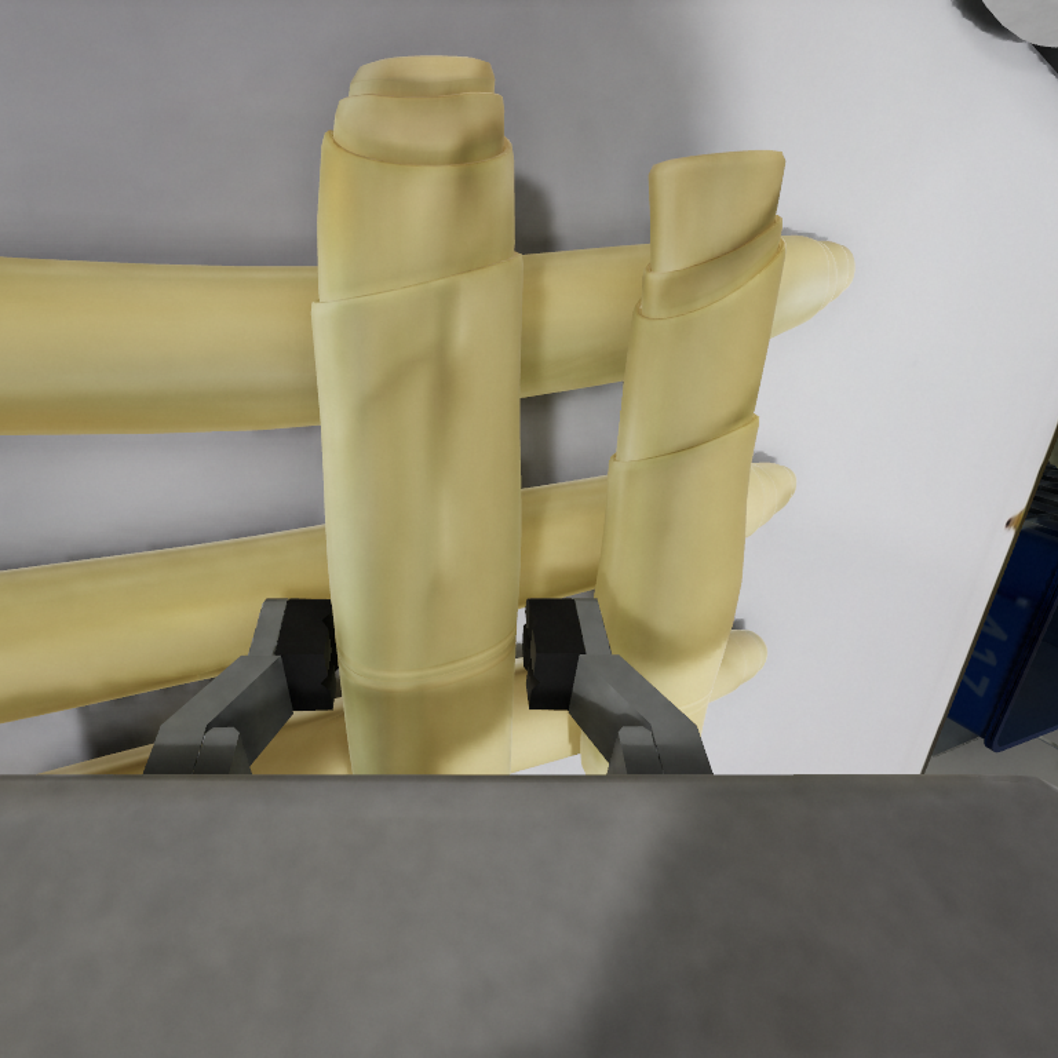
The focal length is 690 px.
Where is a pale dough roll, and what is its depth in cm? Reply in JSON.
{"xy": [728, 323], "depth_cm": 13.7}
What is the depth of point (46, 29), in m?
0.121
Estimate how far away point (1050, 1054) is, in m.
0.075
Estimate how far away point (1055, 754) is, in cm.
127.3
